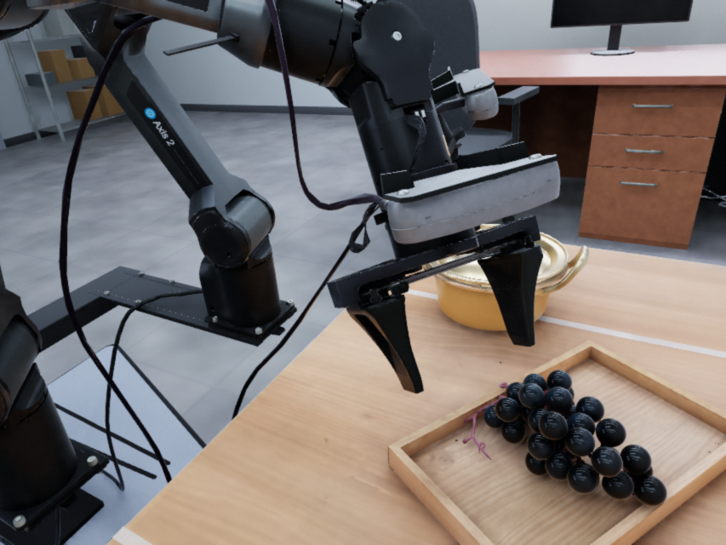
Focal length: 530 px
At what distance from the camera does the point at (463, 322) appear? In centimetres, please.

64.4

Find the real distance, not the image one, between the point at (463, 322) and the point at (568, 364). In centimetres, please.

13.2

Estimate how far from the lens the point at (568, 364) is. In centimetres, please.

55.3

How much distance separates the camera from the point at (294, 465)? In centimetres, please.

47.4

